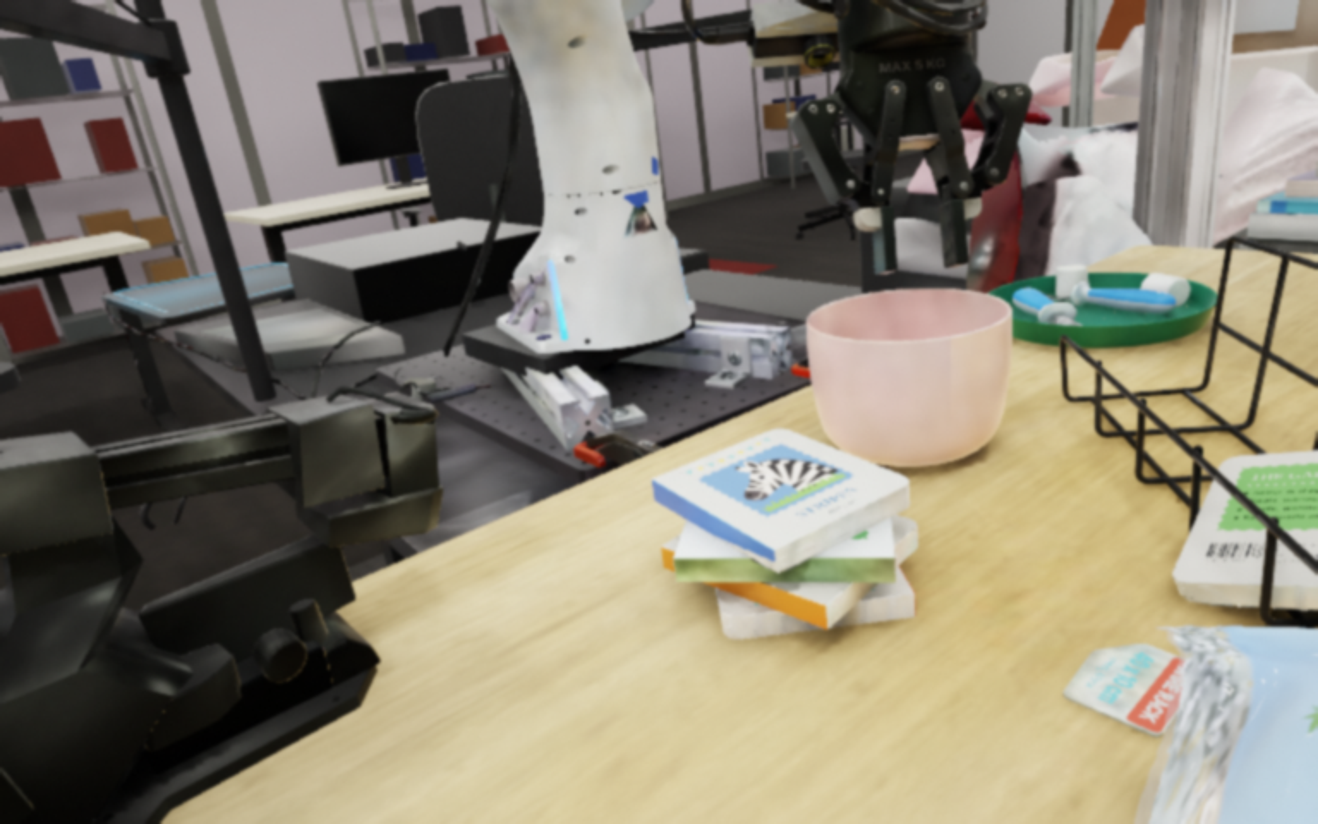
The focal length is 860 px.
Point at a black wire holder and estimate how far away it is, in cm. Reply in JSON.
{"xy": [1267, 584], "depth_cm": 35.3}
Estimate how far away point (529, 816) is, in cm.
31.7
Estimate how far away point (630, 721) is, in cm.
35.8
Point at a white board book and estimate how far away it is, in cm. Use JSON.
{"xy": [702, 550], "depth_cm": 40.3}
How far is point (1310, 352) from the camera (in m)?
0.640
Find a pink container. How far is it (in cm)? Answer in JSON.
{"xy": [901, 400], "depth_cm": 50.8}
